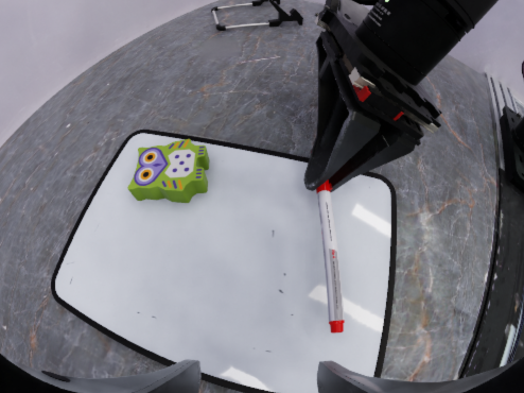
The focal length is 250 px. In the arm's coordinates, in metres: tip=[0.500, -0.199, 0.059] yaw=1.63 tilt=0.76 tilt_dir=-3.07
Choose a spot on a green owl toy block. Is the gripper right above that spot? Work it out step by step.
Green owl toy block: at (156, 165)
Where the gripper would land: (260, 348)
Offset right in the image: about -0.096 m
Offset up in the image: about 0.146 m
Image right, in the arm's axes = (cos(yaw), sin(yaw)) = (cos(1.63), sin(1.63)) = (-0.059, 0.998)
Image up, in the arm's axes = (-sin(yaw), cos(yaw)) = (-0.998, -0.059)
Move = offset right * image right + offset up * image up = -0.096 * (-0.059, 0.998) + 0.146 * (-0.998, -0.059) = (-0.140, -0.104) m
New position = tip + move = (0.500, -0.199) + (-0.140, -0.104) = (0.360, -0.303) m
Distance to move = sqrt((-0.140)^2 + (-0.104)^2) = 0.174 m
Lined up (within 0.02 m)? 0.174 >= 0.02, so no
